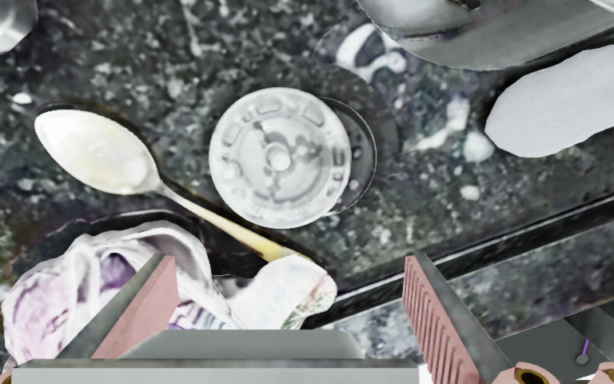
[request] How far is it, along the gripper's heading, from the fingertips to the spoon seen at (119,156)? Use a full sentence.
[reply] To be level with the spoon seen at (119,156), the gripper must still advance 3.4 inches.
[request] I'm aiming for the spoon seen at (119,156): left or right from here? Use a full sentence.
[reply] Relative to my fingers, the spoon seen at (119,156) is on my left.
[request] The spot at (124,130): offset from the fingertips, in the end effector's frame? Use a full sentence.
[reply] Move the gripper 3.8 inches to the left, 1.5 inches up and 3.1 inches forward.
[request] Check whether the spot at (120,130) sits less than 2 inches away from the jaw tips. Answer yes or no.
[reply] No
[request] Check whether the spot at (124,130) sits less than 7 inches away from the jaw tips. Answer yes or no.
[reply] Yes
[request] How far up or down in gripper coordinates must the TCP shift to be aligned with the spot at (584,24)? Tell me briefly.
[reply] You'd move 3.9 inches up.
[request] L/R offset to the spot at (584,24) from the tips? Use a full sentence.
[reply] Laterally, the spot at (584,24) lies away from the gripper tips by 7.7 inches to the right.
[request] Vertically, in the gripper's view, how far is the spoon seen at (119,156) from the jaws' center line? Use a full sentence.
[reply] Relative to where the jaws point in the wrist view, the spoon seen at (119,156) is 0.9 inches up.
